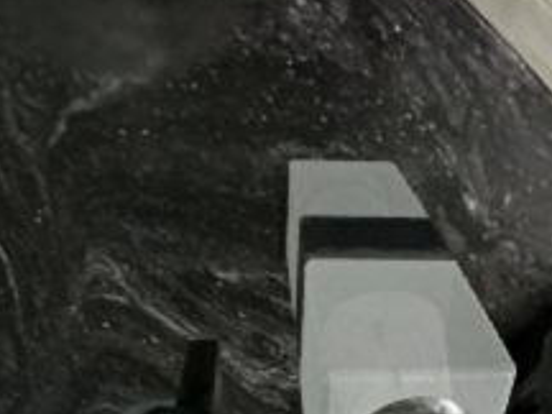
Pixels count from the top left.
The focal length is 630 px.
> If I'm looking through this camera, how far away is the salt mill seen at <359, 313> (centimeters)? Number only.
15.6
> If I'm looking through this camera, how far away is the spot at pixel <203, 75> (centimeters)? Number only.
25.8
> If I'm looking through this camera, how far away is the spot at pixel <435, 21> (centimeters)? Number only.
25.2
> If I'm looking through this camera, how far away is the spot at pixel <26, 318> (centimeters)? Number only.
29.8
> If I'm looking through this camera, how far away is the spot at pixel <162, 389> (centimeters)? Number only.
31.7
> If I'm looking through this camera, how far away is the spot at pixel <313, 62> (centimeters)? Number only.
25.7
